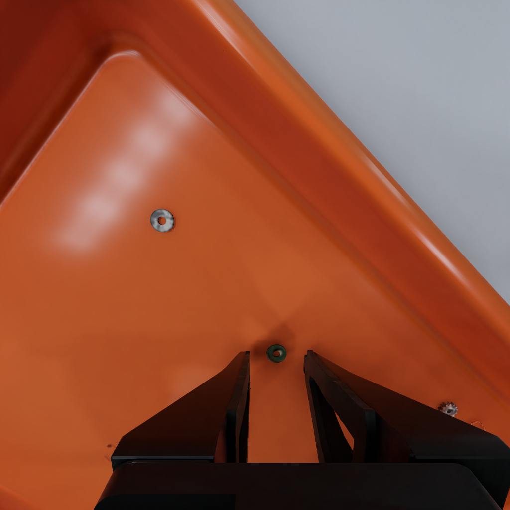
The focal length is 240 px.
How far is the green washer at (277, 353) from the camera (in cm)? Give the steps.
Actual span: about 1.1 cm
Edges: (266, 353), (286, 353)
Span in the image = 286 - 266 = 20 px
Depth = focal length * actual span / span in the image = 240 * 1.1 / 20 = 13.2 cm
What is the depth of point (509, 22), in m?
0.11
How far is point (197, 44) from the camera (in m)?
0.07
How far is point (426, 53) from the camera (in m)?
0.11
